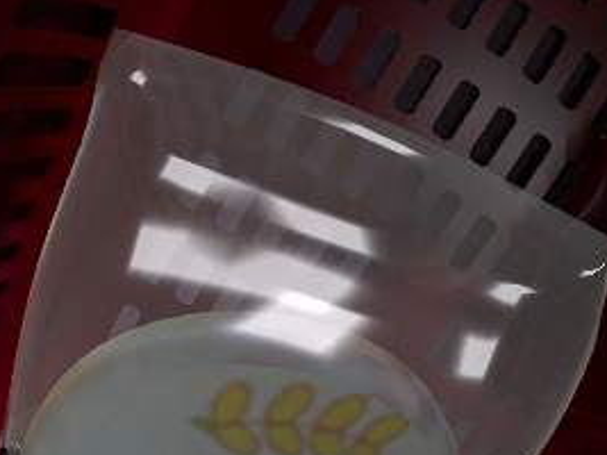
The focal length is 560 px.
The camera depth at the spot at [555, 151] is 13.2 cm.
Checking the spot at [408, 94] against the spot at [7, 233], the one with less depth is the spot at [7, 233].
Depth-wise, of the spot at [135, 14] and the spot at [333, 42], the nearer is the spot at [135, 14].
The spot at [512, 42] is at a depth of 12.8 cm.
